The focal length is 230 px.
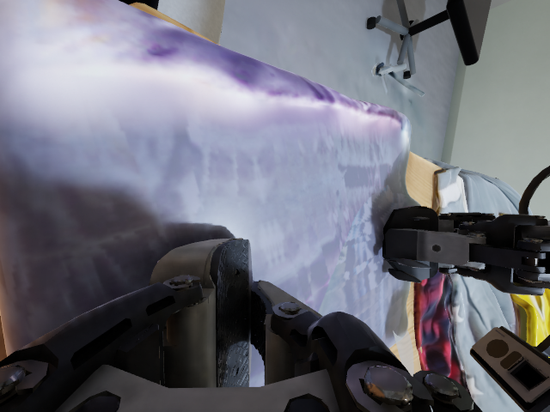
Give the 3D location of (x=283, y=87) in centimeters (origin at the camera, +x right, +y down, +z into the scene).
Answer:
(0.4, -6.0, 11.4)

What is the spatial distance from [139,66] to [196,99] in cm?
1.9

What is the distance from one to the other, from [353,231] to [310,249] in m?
0.04

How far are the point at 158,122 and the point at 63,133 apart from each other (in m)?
0.03

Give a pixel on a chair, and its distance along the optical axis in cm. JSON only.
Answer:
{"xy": [471, 37], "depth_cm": 123.2}

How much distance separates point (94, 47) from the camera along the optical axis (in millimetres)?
69

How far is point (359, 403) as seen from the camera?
2.3 cm

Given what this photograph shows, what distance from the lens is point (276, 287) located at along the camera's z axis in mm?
90

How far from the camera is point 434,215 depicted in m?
0.18

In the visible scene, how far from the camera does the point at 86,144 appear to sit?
0.07 m

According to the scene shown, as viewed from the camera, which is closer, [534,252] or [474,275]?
[534,252]

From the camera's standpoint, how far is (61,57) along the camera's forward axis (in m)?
0.07

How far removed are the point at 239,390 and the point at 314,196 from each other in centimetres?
10.7

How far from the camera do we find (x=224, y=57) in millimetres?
94

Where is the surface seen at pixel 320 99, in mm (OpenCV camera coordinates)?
(27, -63, 132)

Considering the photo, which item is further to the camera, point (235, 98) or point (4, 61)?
point (235, 98)

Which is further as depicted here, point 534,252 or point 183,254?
point 534,252

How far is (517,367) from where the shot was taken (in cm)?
16.7
